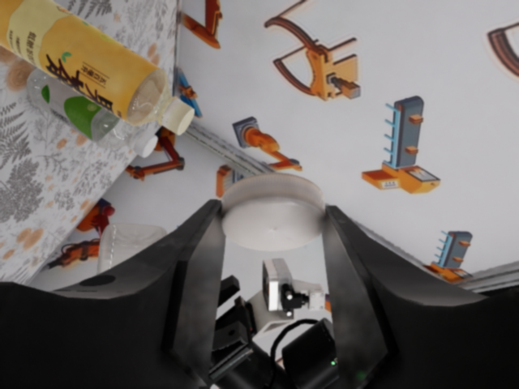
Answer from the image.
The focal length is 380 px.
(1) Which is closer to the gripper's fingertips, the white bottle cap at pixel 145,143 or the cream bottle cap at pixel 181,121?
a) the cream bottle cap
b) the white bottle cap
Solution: a)
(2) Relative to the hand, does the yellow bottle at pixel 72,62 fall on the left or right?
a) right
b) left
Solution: b)
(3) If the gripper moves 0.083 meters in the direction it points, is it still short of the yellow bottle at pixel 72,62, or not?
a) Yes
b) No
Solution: a)
